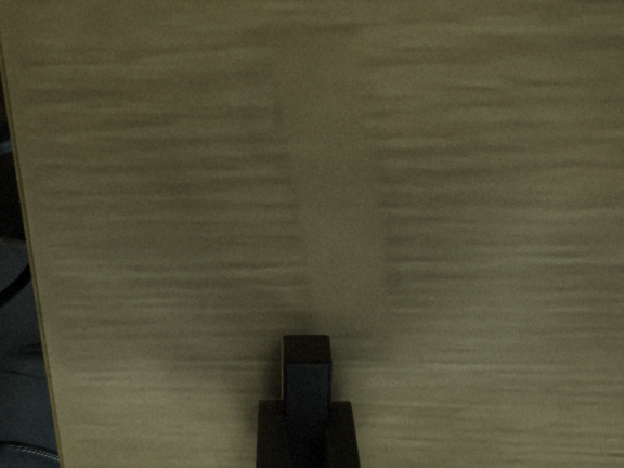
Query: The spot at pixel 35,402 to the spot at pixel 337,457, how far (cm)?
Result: 58.0 cm
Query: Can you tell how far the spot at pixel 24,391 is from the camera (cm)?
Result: 63.6 cm
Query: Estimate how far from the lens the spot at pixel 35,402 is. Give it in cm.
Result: 62.6 cm
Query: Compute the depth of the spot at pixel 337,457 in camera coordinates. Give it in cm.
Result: 13.2 cm
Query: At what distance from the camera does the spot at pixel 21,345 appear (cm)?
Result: 70.0 cm
